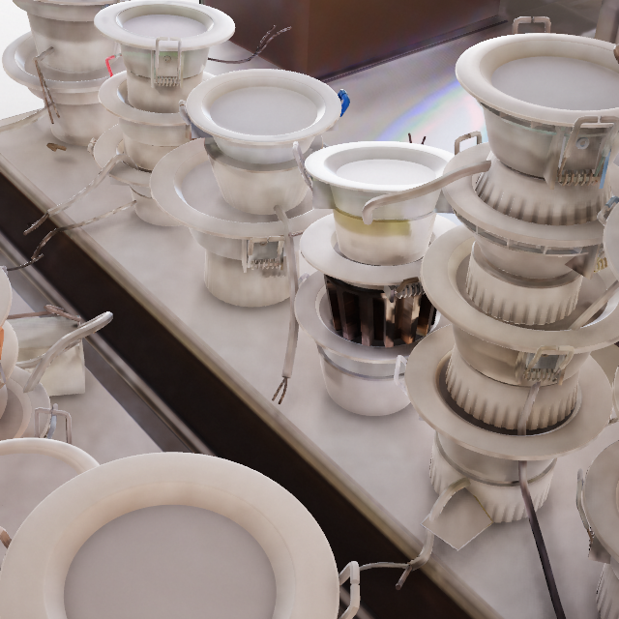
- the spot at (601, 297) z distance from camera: 455 mm
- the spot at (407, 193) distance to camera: 460 mm
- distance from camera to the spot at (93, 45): 825 mm
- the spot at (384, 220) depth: 542 mm
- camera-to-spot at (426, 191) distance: 457 mm
